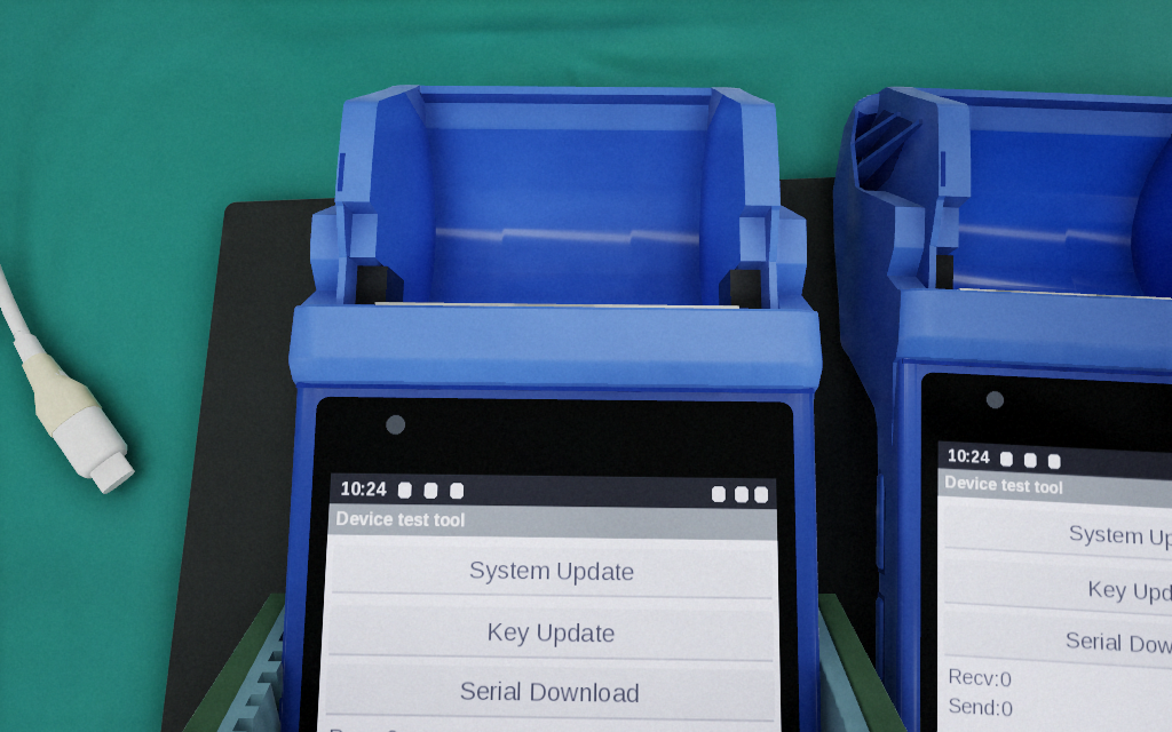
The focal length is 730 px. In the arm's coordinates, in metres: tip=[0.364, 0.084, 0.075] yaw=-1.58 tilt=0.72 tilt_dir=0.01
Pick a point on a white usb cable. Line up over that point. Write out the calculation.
White usb cable: pixel (72, 408)
Spot straight below the gripper: (562, 639)
Error right in the picture: about -0.117 m
Error up in the picture: about 0.051 m
Picture right, in the arm's axes = (cos(yaw), sin(yaw)) = (cos(-1.58), sin(-1.58)) = (-0.009, -1.000)
Picture up, in the arm's axes = (-sin(yaw), cos(yaw)) = (1.000, -0.009)
Move = error right * picture right + error up * picture up = -0.117 * (-0.009, -1.000) + 0.051 * (1.000, -0.009) = (0.052, 0.117) m
Goal = tip + move = (0.364, 0.084) + (0.052, 0.117) = (0.416, 0.201) m
Distance to move = sqrt(0.052^2 + 0.117^2) = 0.128 m
Lined up before the move (within 0.02 m)? 0.128 >= 0.02, so no
